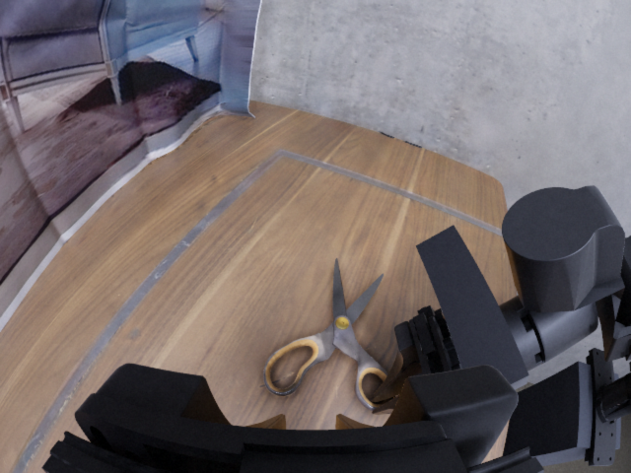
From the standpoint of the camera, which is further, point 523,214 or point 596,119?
point 596,119

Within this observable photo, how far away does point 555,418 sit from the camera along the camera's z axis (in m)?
0.252

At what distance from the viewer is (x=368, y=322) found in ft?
1.013

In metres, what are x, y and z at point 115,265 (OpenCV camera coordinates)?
(-0.279, 0.041, 0.321)

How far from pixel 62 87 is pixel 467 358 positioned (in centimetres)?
49.0

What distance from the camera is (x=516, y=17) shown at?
13.21 inches

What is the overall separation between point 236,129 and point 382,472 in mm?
667

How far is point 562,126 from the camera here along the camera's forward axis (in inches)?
16.63

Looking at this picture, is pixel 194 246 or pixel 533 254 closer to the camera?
pixel 533 254

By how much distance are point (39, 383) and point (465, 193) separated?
2.527 ft

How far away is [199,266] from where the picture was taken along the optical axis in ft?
1.111

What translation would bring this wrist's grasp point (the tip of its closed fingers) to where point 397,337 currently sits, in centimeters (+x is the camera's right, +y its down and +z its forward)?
(5.8, -3.3, 4.4)

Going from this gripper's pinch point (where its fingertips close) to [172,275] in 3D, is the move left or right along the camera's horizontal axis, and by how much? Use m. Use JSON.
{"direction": "left", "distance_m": 0.181}

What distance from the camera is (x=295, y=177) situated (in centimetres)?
48.4

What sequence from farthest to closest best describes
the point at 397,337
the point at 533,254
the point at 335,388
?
the point at 335,388 → the point at 397,337 → the point at 533,254

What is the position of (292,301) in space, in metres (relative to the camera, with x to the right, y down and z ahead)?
(-0.027, 0.075, 0.320)

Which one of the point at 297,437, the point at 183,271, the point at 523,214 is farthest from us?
the point at 183,271

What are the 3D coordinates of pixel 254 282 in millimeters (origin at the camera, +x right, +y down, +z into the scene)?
(-74, 56, 332)

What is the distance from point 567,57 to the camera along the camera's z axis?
325 millimetres

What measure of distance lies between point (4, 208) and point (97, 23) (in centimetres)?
28.9

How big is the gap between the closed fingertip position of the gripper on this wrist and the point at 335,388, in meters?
0.136

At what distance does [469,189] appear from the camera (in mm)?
526

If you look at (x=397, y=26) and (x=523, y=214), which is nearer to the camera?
(x=523, y=214)

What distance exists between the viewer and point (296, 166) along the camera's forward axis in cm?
51.1

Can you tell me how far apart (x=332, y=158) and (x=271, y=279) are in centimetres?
30.5

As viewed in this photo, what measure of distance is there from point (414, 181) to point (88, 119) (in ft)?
1.911

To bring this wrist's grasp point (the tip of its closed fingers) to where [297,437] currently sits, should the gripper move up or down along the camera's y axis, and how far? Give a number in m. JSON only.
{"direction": "up", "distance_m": 0.074}
